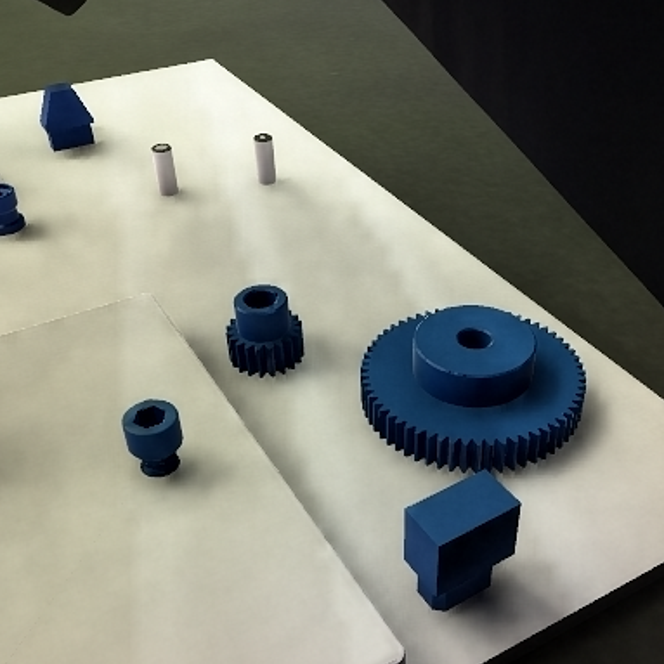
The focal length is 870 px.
Between the small blue block at (68, 111) and the small blue peg at (149, 423), the more distant from the lens is the small blue block.
At its longest, the small blue peg at (149, 423) measures roughly 2 cm.
To grasp the small blue block at (68, 111), the gripper must open about 2 cm.
In this image, the depth of the small blue plug at (4, 195) is roughly 31 cm.
